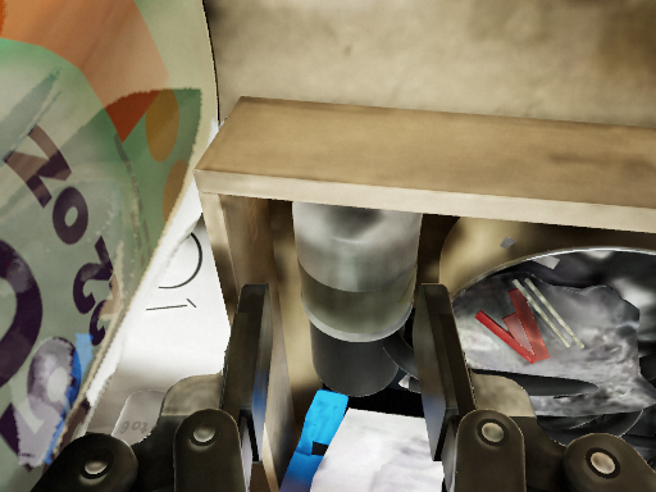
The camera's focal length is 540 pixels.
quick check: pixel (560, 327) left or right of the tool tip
right
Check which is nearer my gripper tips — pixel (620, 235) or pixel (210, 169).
pixel (210, 169)
